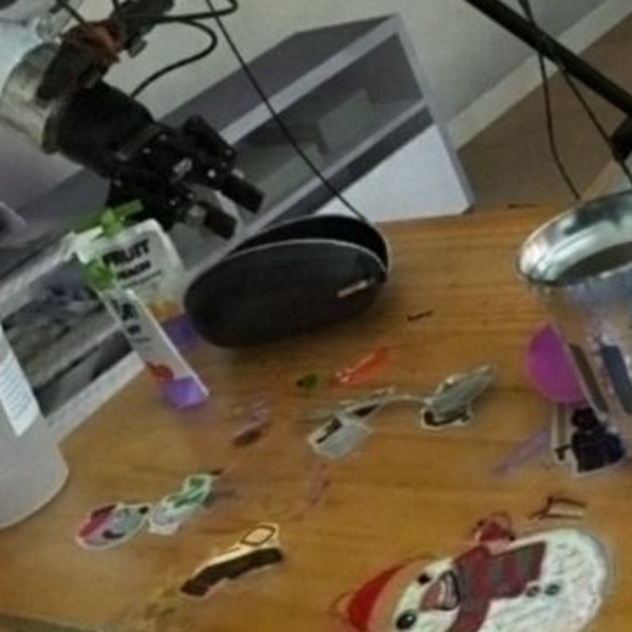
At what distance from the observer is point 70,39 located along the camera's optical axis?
3.417 feet

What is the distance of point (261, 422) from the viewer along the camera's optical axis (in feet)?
3.103

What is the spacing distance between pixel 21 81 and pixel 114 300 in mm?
258

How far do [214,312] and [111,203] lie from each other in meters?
0.169

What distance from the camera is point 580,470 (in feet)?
2.394

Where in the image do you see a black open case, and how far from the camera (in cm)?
(316, 284), 100.2 cm

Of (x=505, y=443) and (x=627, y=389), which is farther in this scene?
(x=505, y=443)

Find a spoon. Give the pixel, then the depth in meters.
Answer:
(466, 387), 0.857 meters

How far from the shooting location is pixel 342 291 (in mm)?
990

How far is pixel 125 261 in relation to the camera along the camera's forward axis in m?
1.109

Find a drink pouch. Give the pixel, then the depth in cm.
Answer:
(170, 373), 100.9 cm

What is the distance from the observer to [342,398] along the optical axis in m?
0.927

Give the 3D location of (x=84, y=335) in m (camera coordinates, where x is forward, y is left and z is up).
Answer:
(3.035, 0.515, -0.044)

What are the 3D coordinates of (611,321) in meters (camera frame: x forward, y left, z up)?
(0.661, -0.146, -0.003)

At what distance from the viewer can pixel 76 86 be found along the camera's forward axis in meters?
1.138

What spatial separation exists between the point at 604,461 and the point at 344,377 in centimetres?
26.8

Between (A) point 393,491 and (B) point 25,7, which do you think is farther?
(B) point 25,7

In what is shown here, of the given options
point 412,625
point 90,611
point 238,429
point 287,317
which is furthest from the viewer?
point 287,317

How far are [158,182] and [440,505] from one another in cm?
50.3

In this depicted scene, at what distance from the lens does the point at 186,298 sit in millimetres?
1057
